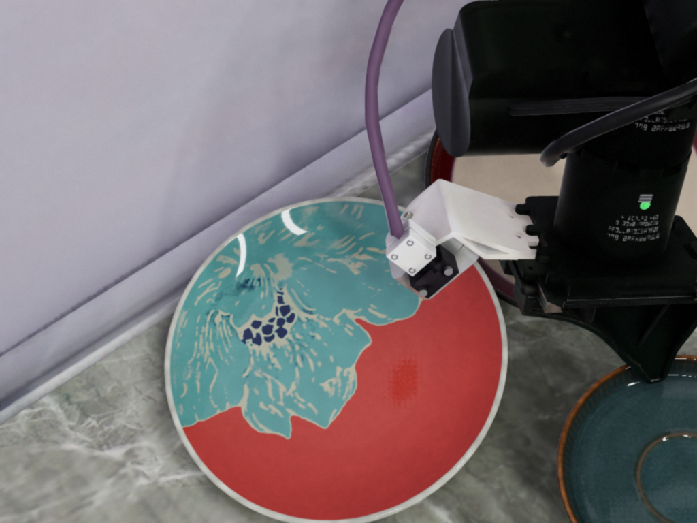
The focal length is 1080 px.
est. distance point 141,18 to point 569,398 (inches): 13.7
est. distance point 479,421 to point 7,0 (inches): 14.0
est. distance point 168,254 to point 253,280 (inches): 3.6
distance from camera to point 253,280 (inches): 27.9
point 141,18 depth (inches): 21.9
